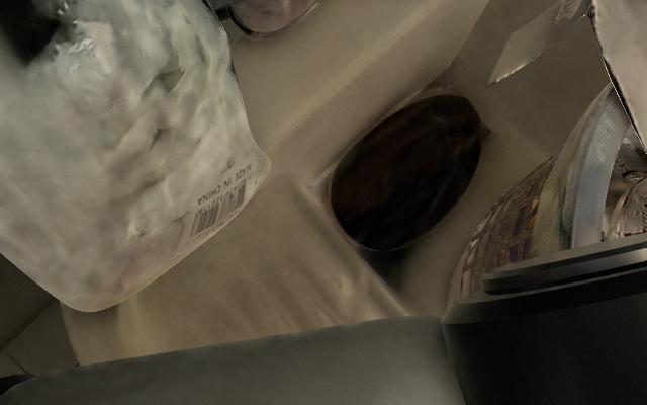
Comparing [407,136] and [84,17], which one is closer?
[84,17]

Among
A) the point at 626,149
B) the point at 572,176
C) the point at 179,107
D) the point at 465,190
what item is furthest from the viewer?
the point at 465,190

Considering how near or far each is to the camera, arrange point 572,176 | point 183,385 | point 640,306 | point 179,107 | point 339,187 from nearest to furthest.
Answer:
point 640,306
point 183,385
point 179,107
point 572,176
point 339,187

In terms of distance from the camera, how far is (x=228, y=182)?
1.395 ft

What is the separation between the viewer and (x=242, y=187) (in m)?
0.437

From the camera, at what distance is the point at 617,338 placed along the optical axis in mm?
144

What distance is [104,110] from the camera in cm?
33.6

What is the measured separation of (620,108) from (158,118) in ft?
0.719

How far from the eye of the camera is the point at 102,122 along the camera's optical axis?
337 millimetres

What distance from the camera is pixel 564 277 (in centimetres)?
15.6

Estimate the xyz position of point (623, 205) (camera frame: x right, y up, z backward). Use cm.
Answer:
(15.9, -0.1, -49.6)

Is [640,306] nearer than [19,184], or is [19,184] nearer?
[640,306]

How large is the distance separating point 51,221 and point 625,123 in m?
0.263

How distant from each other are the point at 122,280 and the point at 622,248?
0.981ft

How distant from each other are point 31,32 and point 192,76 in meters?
0.069

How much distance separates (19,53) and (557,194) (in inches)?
10.03

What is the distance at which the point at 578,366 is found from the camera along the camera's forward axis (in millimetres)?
146

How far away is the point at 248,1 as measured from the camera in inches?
18.38

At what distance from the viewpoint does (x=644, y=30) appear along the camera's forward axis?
0.437 metres

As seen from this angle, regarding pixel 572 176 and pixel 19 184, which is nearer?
pixel 19 184

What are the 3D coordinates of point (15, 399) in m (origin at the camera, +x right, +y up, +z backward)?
(-0.072, -0.046, -0.219)

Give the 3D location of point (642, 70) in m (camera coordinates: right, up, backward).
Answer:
(0.149, 0.062, -0.437)

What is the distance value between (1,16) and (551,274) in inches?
8.65
